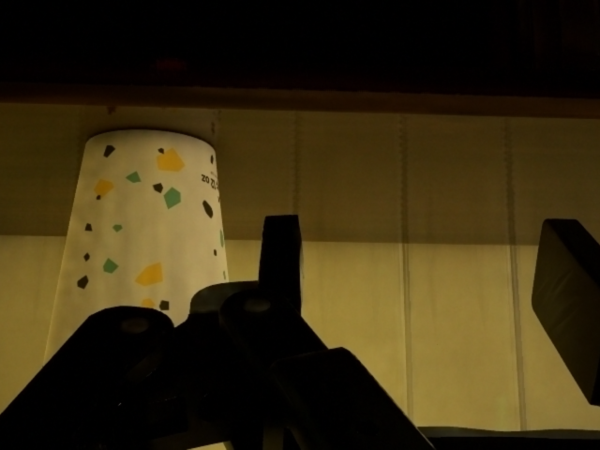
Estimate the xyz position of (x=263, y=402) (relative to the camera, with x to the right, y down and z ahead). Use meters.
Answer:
(-0.005, 0.024, 0.106)

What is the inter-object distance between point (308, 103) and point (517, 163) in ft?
0.411

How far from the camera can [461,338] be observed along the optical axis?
1.939 ft

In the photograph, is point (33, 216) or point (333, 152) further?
point (33, 216)

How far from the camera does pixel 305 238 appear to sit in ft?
1.847

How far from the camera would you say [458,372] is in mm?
586

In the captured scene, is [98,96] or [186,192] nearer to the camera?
[98,96]

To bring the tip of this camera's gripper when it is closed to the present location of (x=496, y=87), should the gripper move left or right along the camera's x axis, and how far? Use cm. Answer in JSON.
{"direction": "right", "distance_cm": 5.3}

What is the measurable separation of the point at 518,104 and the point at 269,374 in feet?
0.793

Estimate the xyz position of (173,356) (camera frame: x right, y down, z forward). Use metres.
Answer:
(-0.019, 0.020, 0.120)

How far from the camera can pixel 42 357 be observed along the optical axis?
1.855ft

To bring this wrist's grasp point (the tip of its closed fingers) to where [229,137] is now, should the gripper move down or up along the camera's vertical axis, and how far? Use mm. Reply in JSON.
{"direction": "up", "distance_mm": 45}

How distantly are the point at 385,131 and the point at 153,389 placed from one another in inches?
9.36

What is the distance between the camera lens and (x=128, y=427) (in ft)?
0.399

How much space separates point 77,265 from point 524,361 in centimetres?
38.3

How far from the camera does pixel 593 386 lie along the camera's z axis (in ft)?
0.459

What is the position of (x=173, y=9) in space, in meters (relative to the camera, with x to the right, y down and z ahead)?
(-0.077, -0.131, 0.479)

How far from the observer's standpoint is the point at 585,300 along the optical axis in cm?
14.3

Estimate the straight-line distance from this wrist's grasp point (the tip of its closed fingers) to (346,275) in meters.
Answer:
0.423

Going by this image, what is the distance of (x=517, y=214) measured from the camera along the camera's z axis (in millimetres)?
486

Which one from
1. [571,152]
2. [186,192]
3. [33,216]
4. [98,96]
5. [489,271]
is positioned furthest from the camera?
[489,271]

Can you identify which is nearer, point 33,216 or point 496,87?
point 496,87

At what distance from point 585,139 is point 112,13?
0.291 metres

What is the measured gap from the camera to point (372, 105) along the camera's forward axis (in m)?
0.313

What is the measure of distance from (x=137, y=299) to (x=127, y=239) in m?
0.025

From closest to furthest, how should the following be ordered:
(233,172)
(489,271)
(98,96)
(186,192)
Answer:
(98,96) → (186,192) → (233,172) → (489,271)

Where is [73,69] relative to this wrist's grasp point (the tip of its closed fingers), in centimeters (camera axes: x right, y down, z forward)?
(-11.4, -6.8, 13.4)
